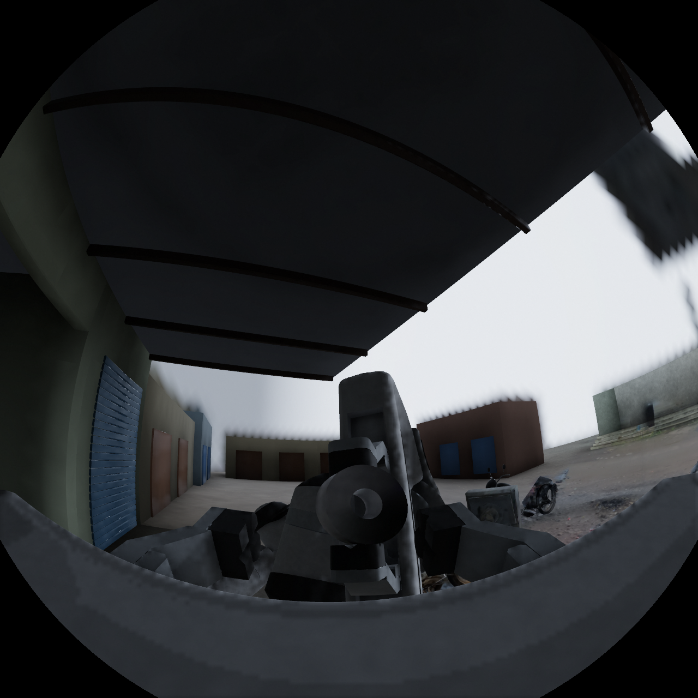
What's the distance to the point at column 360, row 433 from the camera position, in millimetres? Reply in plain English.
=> Along the camera's viewing axis, the point at column 360, row 433 is 164 mm out.
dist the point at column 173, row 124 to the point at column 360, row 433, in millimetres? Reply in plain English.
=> In the real scene, the point at column 173, row 124 and the point at column 360, row 433 are separated by 1792 mm, point to point.
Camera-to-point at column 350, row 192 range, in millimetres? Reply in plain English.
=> Along the camera's viewing axis, the point at column 350, row 192 is 1578 mm out.
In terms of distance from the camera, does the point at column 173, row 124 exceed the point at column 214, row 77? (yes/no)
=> yes
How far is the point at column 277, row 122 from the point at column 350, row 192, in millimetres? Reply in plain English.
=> A straight line from the point at column 277, row 122 to the point at column 350, row 192 would be 669 mm long.
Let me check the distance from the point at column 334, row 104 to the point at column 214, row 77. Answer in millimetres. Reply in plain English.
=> The distance of the point at column 334, row 104 from the point at column 214, row 77 is about 648 mm.
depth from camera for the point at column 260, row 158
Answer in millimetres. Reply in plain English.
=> The camera depth at the point at column 260, row 158 is 1276 mm.
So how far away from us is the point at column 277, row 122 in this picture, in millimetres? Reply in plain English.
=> The estimated depth of the point at column 277, row 122 from the camera is 1073 mm.
